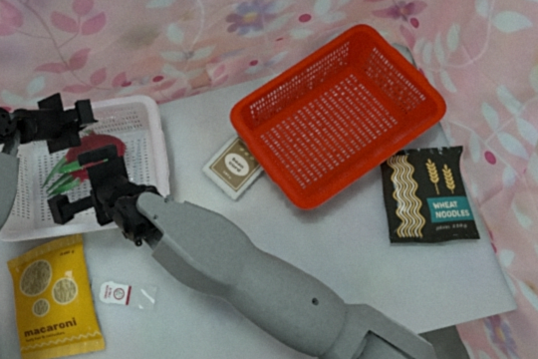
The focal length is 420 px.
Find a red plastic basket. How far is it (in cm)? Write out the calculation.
Pixel: (357, 163)
Endpoints: (261, 166), (410, 61)
Span in the image = √((410 − 261)² + (166 − 61)²) = 182 px
True span ≈ 36.8 cm
Distance from the camera = focal length × true span ÷ span in the image = 420 × 36.8 ÷ 182 = 84.9 cm
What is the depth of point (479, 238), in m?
0.81
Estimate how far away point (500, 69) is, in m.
0.64
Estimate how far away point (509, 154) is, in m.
0.71
